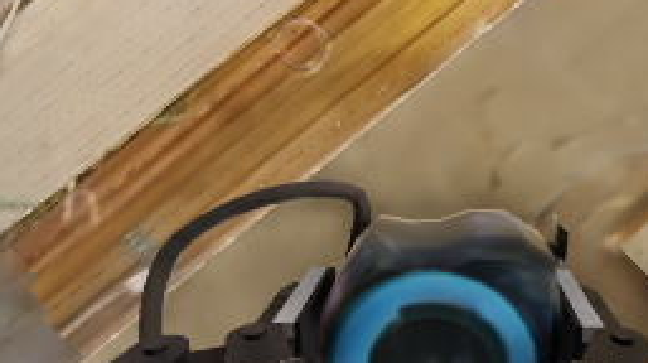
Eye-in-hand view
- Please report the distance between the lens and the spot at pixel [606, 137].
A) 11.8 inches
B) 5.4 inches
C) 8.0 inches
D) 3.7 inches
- B) 5.4 inches
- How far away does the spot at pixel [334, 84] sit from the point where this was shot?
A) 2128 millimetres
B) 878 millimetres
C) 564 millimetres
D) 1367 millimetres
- B) 878 millimetres
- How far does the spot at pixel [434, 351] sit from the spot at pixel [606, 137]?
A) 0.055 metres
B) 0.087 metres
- B) 0.087 metres
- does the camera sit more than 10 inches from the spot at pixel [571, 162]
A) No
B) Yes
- A) No
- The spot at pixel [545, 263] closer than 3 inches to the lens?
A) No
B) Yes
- A) No
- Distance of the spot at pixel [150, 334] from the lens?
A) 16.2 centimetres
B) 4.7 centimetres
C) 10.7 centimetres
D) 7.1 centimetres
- A) 16.2 centimetres
